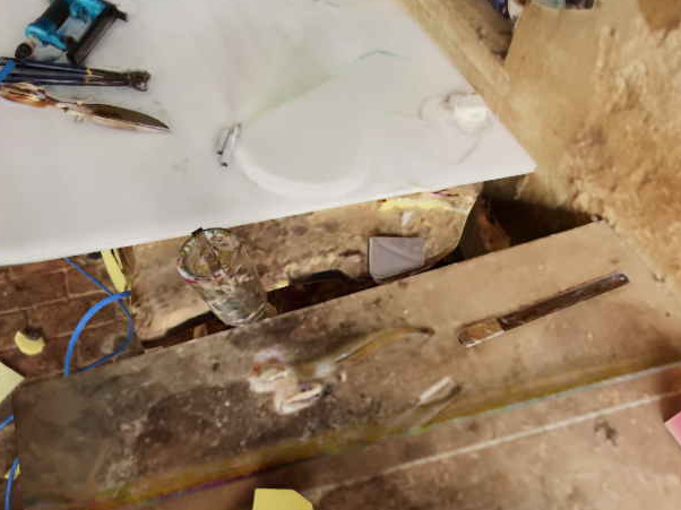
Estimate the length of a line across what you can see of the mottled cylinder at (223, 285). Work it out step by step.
True size ≈ 13.9 cm
Opposite edges: (195, 229), (244, 325)
Size in pixels = √((244 − 195)² + (325 − 229)²) = 108 px
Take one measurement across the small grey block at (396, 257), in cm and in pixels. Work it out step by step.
True size ≈ 8.7 cm
Opposite edges: (367, 257), (424, 257)
Size in pixels = 424 − 367 = 57 px
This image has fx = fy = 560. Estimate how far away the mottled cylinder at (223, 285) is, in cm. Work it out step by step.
Distance from the camera = focal length × true size ÷ size in pixels = 560 × 13.9 ÷ 108 = 72.1 cm
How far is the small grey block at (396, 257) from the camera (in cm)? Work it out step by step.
Distance from the camera = focal length × true size ÷ size in pixels = 560 × 8.7 ÷ 57 = 85.5 cm
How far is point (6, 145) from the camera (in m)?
0.836
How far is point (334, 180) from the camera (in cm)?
90.9
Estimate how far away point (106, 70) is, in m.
0.948
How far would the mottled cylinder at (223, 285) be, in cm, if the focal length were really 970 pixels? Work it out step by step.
Distance from the camera = focal length × true size ÷ size in pixels = 970 × 13.9 ÷ 108 = 124.8 cm
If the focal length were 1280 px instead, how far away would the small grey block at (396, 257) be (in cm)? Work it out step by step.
Distance from the camera = focal length × true size ÷ size in pixels = 1280 × 8.7 ÷ 57 = 195.4 cm
